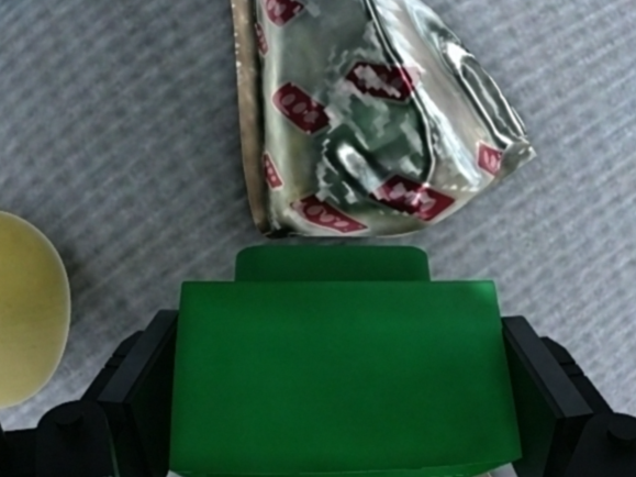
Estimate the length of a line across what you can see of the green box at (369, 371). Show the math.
Physical size ≈ 6.3 cm
Opposite edges: (173, 371), (508, 371)
Size in the image = 508 - 173 = 335 px
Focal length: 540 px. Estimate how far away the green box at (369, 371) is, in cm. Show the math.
Distance from the camera = focal length * physical size / size in the image = 540 * 6.3 / 335 = 10.2 cm
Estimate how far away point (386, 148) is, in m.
0.17
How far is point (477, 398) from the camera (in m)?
0.10
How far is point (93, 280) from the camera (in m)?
0.20
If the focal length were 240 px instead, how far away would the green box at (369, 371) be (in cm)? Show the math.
Distance from the camera = focal length * physical size / size in the image = 240 * 6.3 / 335 = 4.5 cm
